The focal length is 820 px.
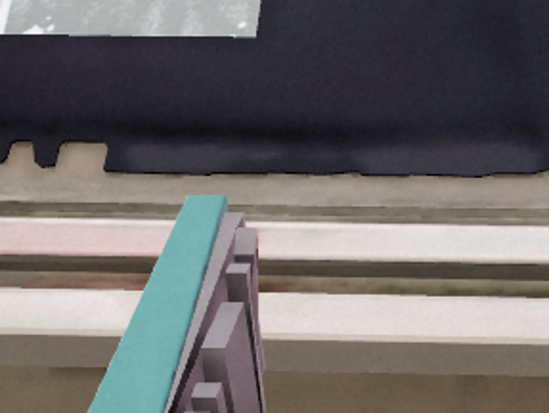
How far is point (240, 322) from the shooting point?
0.074m

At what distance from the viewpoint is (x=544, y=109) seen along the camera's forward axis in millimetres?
391

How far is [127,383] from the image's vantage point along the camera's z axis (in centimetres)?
6.7

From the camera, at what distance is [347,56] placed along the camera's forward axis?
1.389 feet

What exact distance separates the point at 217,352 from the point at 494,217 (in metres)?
0.324

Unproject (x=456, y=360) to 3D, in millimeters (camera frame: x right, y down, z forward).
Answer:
(74, 63, 329)

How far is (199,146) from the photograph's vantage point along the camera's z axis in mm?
406

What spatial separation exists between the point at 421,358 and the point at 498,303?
0.040 metres

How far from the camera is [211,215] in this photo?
8.4 cm

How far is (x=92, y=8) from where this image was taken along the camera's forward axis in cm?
46.0

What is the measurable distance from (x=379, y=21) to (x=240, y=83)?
0.081 m

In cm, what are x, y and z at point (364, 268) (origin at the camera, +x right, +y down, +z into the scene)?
(3.7, 2.6, 33.9)

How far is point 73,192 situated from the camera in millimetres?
405

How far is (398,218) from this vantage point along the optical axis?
38.2 cm

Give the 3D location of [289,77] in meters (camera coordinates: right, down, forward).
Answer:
(0.008, -0.066, 0.421)
